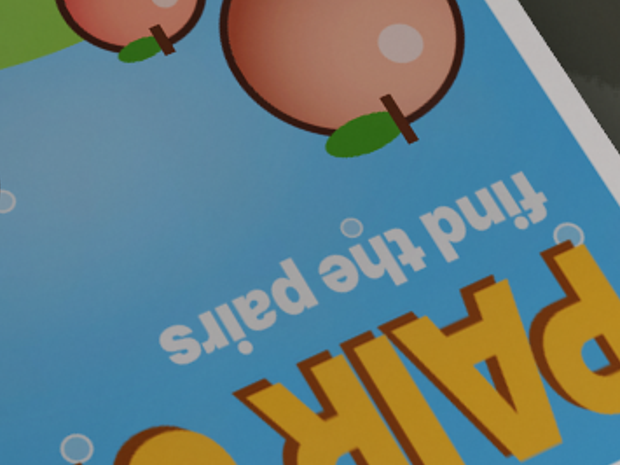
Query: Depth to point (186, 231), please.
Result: approximately 53.6cm
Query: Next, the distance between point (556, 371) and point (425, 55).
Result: approximately 5.5cm
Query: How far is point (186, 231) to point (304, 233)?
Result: approximately 1.7cm
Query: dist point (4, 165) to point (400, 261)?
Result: approximately 5.9cm
